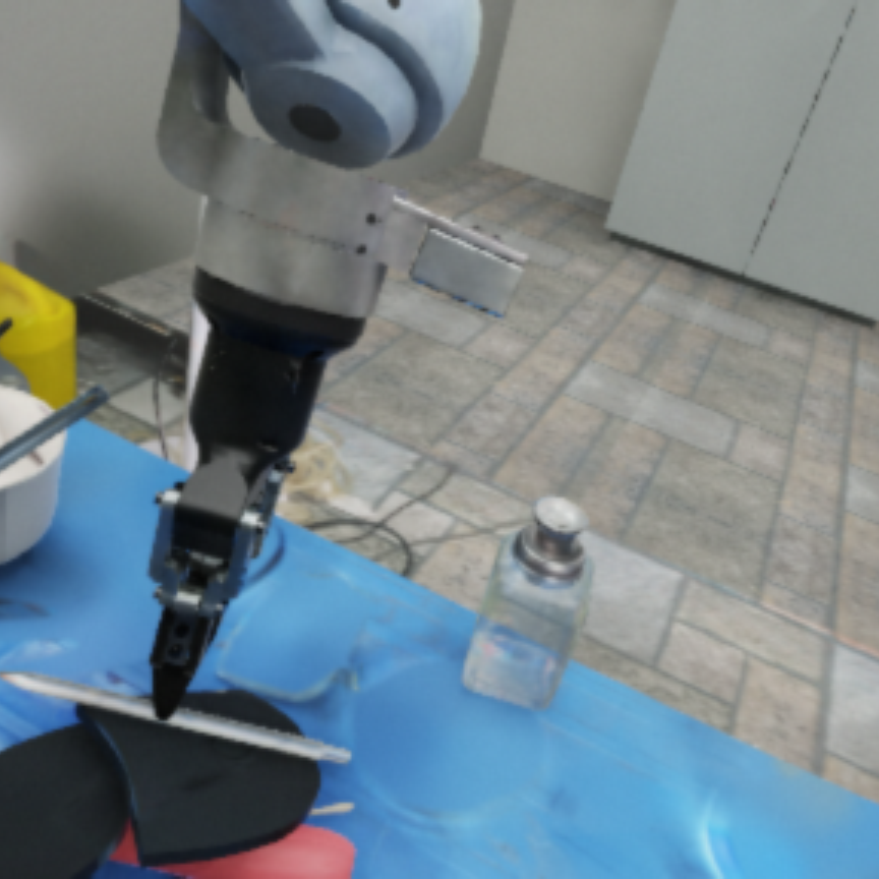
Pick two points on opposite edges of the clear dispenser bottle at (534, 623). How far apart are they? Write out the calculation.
Actual size ≈ 5.4 cm
Edge pixels: (479, 607), (579, 637)
Apparent size = √((579 - 479)² + (637 - 607)²) = 104 px
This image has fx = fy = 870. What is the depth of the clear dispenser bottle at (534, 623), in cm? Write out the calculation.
Depth = focal length × actual size / apparent size = 870 × 5.4 / 104 = 45.2 cm
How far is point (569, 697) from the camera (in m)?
0.502
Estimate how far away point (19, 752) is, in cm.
38.2
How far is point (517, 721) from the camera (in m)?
0.478
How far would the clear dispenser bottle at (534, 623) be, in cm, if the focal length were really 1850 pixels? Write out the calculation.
Depth = focal length × actual size / apparent size = 1850 × 5.4 / 104 = 96.1 cm
